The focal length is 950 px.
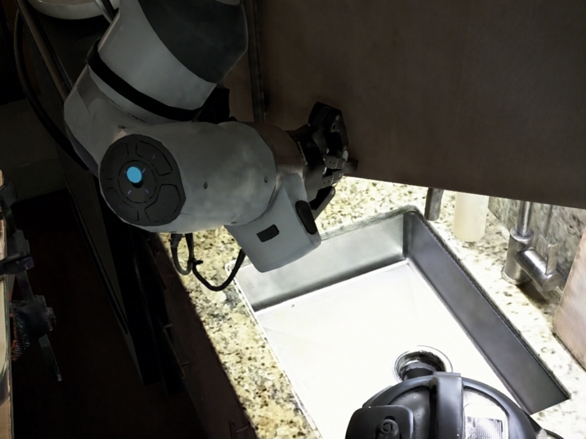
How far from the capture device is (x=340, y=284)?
6.303ft

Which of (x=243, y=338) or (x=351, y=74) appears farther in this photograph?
(x=243, y=338)

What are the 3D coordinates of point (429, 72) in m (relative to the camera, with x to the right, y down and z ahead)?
(0.131, -0.142, 0.908)

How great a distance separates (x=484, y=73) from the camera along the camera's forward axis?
2.930ft

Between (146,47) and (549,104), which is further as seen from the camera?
(549,104)

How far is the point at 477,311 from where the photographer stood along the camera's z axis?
1.735 meters

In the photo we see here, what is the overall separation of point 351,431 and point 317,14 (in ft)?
1.807

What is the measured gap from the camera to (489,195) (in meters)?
0.992

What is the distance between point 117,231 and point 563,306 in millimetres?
1036

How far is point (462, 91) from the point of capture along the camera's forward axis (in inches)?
35.97

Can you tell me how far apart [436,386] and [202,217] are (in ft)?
1.879

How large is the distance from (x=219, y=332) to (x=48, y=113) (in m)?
1.255

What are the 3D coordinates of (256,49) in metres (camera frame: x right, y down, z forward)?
(-0.035, -0.163, 0.905)

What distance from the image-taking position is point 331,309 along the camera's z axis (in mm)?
1875

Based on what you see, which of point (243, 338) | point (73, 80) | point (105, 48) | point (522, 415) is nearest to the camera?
point (105, 48)

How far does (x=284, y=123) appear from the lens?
3.278 feet

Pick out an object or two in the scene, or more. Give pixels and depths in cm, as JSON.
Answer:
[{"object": "soap bottle", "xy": [474, 214], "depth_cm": 172.3}, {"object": "faucet", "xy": [520, 266], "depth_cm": 166.7}]

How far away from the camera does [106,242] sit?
7.250 ft
